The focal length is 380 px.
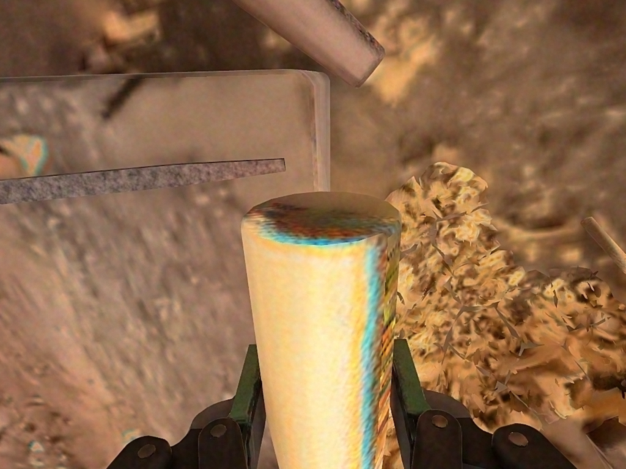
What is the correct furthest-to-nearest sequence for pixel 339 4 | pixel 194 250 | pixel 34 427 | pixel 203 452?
1. pixel 339 4
2. pixel 34 427
3. pixel 194 250
4. pixel 203 452

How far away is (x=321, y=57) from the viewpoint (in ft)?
0.873

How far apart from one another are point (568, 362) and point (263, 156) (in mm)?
328

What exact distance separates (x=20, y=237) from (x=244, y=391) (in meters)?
0.137

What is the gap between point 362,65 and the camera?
261mm

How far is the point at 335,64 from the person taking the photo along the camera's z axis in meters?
0.265

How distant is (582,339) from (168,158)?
357mm

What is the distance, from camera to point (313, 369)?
11.1cm

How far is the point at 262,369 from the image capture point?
0.127m

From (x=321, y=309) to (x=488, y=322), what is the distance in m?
0.298

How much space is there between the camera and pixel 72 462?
0.231 metres

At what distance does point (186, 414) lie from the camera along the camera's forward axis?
0.211 m

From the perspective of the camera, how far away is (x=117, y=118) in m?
0.157

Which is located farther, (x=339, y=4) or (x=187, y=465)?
(x=339, y=4)

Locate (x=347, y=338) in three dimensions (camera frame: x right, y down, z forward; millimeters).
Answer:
(10, 29, 108)

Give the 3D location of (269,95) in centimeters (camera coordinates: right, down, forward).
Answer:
(-1.7, -5.5, 15.0)

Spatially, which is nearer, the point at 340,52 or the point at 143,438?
the point at 143,438
